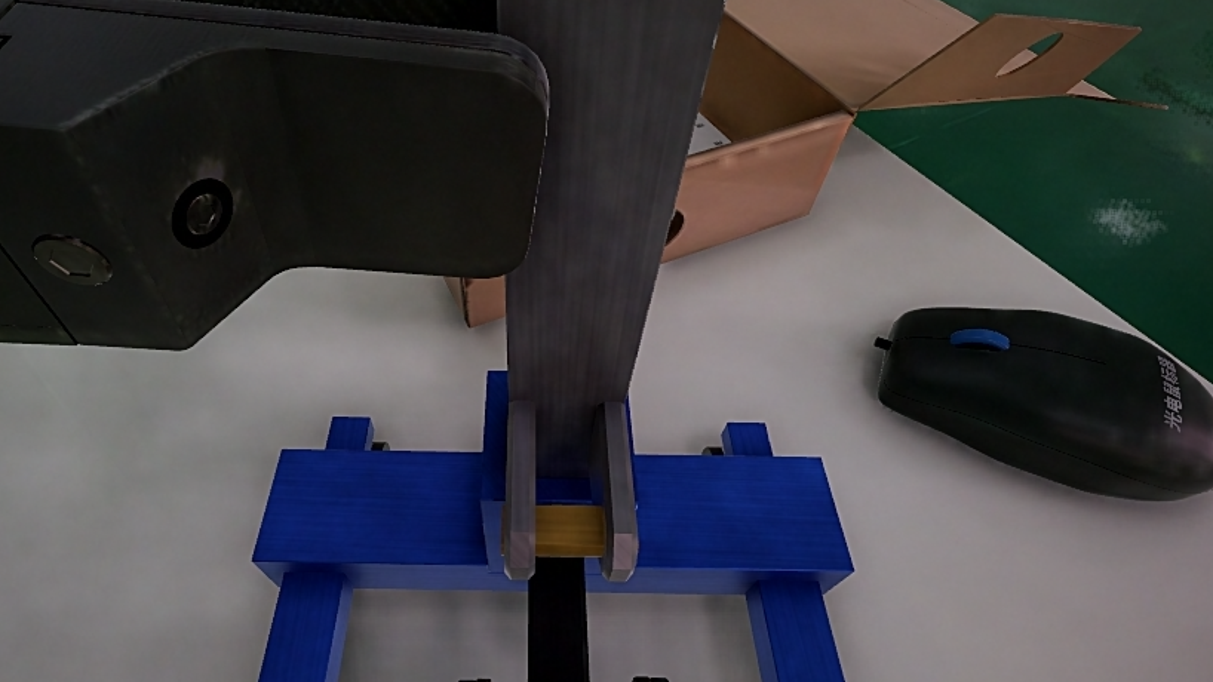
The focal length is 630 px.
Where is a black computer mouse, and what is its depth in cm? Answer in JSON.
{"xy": [1071, 405], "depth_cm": 19.9}
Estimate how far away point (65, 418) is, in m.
0.235
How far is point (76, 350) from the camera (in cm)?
25.4
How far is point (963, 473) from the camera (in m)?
0.221
